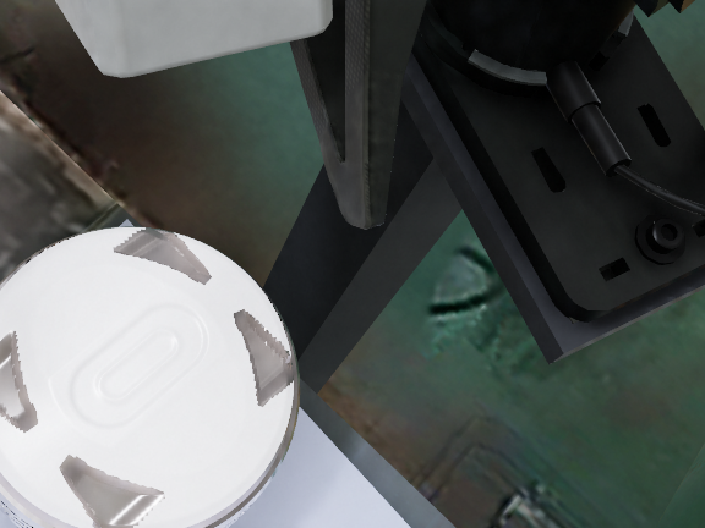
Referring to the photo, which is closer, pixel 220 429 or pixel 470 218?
pixel 220 429

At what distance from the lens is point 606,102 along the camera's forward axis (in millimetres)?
397

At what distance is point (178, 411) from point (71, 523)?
0.115 ft

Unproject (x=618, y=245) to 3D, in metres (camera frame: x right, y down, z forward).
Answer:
(0.078, -0.006, 0.380)

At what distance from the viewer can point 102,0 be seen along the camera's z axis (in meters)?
0.161

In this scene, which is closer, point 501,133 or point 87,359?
point 87,359

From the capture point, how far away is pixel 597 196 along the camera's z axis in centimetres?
38.4

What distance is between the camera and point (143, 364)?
310 millimetres

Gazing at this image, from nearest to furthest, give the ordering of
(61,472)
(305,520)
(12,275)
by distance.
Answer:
(61,472) < (12,275) < (305,520)

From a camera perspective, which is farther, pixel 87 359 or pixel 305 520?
pixel 305 520

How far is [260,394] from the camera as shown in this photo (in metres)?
0.319

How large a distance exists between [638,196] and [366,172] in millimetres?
139

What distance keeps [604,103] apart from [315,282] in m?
0.235

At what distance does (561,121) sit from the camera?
0.390m

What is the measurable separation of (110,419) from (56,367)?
17 millimetres

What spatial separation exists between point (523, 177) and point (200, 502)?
139 millimetres

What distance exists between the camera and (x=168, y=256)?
1.076ft

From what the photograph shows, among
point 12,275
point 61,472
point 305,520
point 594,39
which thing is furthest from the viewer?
point 594,39

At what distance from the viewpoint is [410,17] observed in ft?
0.851

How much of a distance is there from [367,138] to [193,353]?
0.076 m

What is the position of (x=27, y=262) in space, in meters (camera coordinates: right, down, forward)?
(-0.081, 0.000, 0.328)

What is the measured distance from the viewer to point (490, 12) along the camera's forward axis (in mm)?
364

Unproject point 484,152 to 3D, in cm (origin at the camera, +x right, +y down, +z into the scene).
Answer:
(3.9, -3.3, 38.3)
